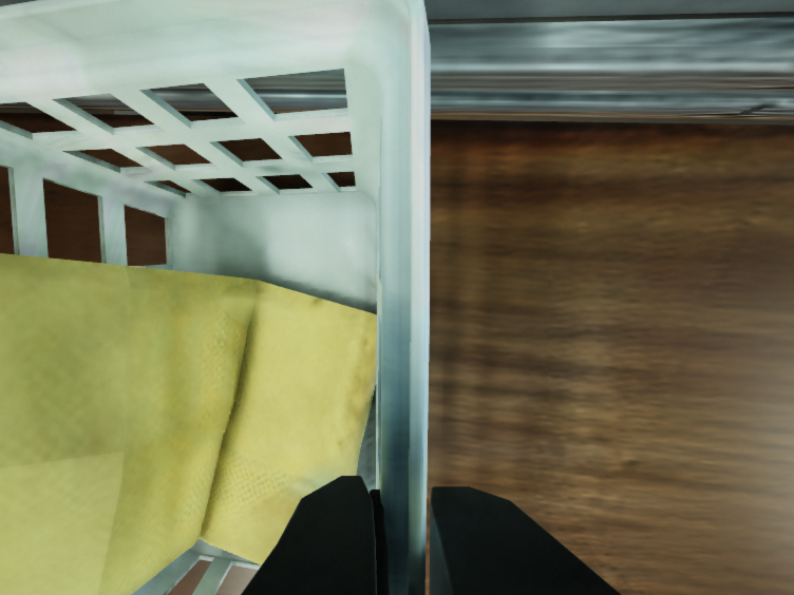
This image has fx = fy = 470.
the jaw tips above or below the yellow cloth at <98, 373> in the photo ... below
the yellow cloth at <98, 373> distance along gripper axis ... 1.2 centimeters
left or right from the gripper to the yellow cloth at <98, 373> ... left
